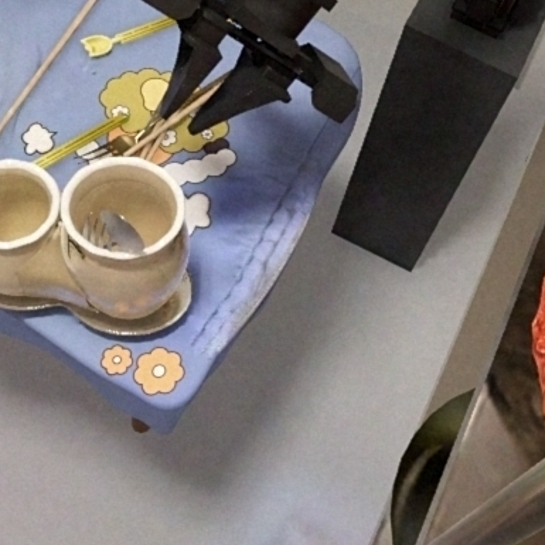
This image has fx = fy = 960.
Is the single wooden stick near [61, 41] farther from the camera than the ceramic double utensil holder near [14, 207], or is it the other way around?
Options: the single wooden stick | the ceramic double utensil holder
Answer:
the single wooden stick
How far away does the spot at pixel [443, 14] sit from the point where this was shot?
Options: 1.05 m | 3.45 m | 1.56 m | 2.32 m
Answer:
1.05 m
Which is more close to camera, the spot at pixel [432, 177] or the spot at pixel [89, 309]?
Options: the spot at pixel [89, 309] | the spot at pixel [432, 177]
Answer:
the spot at pixel [89, 309]
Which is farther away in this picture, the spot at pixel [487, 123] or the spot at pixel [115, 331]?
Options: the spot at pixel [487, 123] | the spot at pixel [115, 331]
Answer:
the spot at pixel [487, 123]
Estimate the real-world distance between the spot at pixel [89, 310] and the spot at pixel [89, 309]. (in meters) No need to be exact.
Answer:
0.03 m
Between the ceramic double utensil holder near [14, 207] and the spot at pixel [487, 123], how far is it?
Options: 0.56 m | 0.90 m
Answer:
0.56 m
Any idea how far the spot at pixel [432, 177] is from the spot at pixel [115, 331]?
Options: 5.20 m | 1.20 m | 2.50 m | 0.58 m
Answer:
0.58 m
